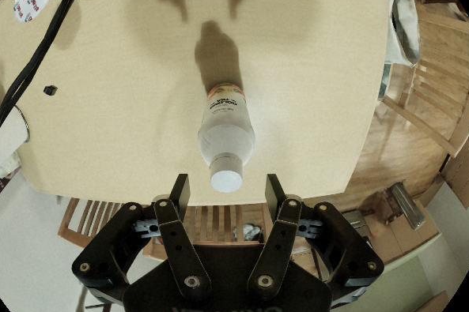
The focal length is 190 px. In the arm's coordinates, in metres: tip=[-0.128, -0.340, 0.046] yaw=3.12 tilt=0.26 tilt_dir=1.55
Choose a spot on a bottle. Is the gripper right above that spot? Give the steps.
Bottle: at (216, 133)
Spot straight below the gripper: (227, 174)
Gap right in the picture ≈ -0.011 m
Gap up in the picture ≈ 0.015 m
Picture right, in the arm's axes = (cos(yaw), sin(yaw)) = (cos(3.12), sin(3.12)) = (-1.000, 0.022)
Picture up, in the arm's axes = (-sin(yaw), cos(yaw)) = (-0.022, -1.000)
Move = gap right * picture right + gap up * picture up = -0.011 * (-1.000, 0.022) + 0.015 * (-0.022, -1.000) = (0.011, -0.015) m
New position = tip + move = (-0.128, -0.340) + (0.011, -0.015) = (-0.117, -0.355) m
Distance to move = sqrt(0.011^2 + (-0.015)^2) = 0.019 m
Lined up (within 0.02 m)? 0.019 < 0.02, so yes
